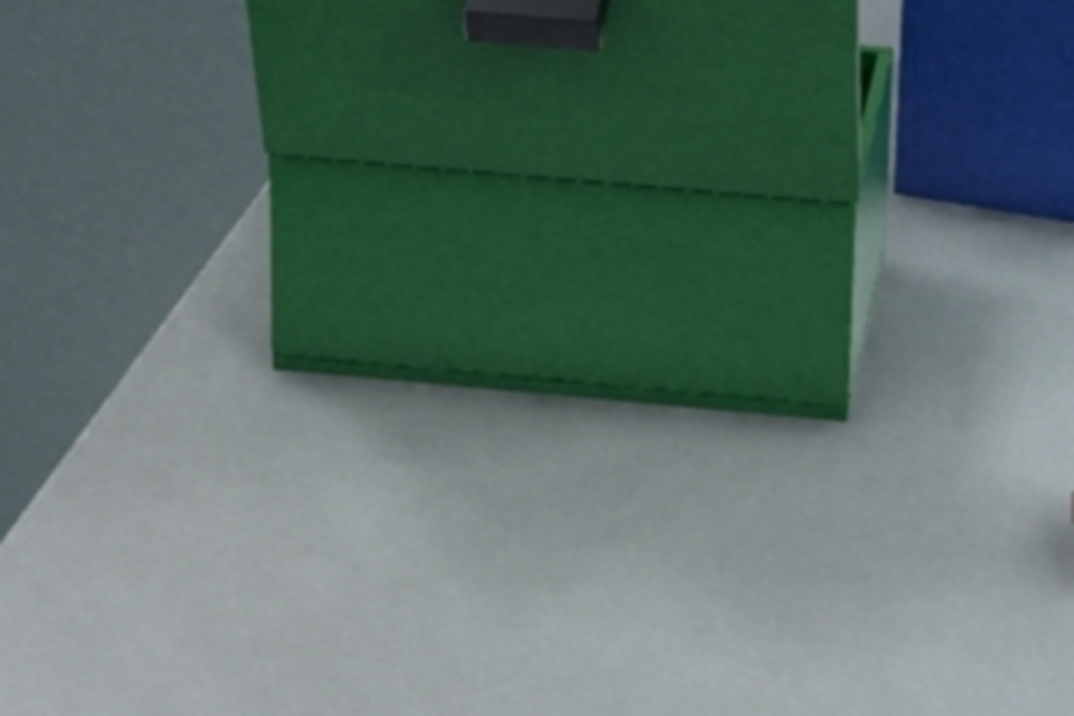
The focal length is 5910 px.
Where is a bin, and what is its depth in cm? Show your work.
Position in the image: (558, 103)
Opposite edges: (261, 138), (888, 186)
Size in pixels = sqrt((888 - 261)^2 + (186 - 138)^2) = 629 px
Real size ≈ 17.7 cm
Distance from the camera = focal length * real size / size in pixels = 5910 * 17.7 / 629 = 166.3 cm
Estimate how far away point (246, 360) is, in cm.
168.7
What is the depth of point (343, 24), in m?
1.60
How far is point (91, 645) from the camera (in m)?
1.55
